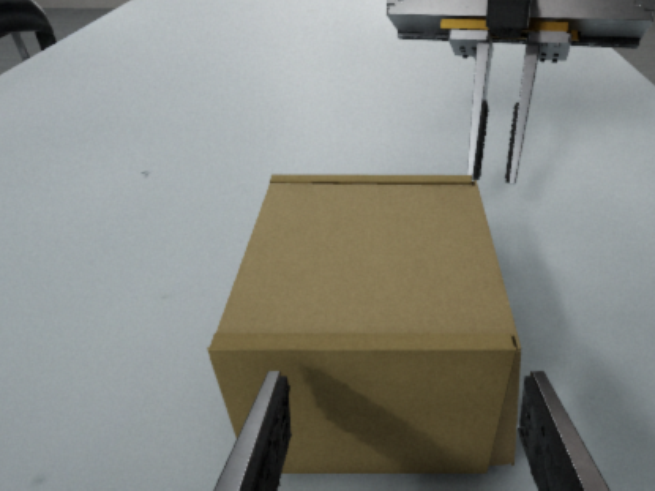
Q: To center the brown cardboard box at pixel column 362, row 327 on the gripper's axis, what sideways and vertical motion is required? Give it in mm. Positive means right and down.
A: -14, -14
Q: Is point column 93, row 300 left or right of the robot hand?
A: left
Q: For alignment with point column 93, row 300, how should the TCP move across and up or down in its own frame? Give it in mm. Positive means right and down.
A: -176, +35
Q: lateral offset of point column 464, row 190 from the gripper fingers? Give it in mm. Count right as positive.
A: +31
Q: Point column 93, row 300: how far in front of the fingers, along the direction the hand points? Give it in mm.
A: 127
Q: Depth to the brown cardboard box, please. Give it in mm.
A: 164
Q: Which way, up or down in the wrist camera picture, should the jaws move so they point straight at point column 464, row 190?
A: up
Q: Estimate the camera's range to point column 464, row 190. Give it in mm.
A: 232
